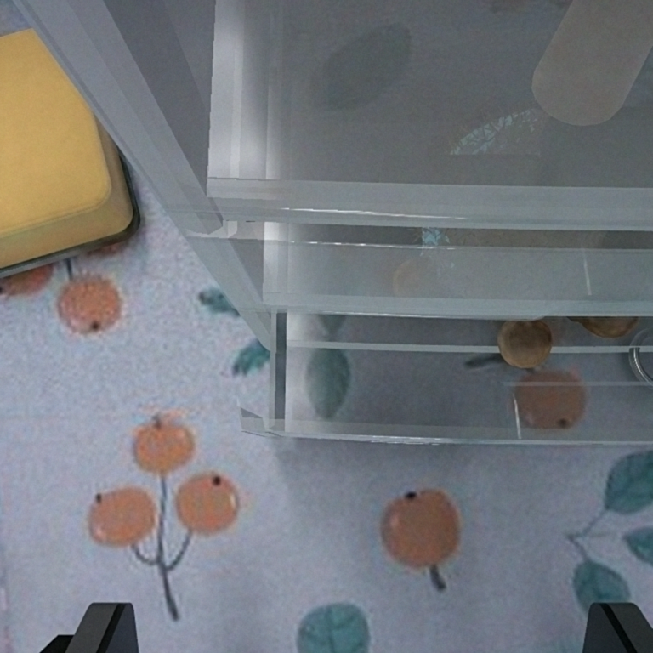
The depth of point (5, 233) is 198 mm.
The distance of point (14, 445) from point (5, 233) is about 72 mm.
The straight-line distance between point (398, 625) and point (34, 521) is 125 mm.
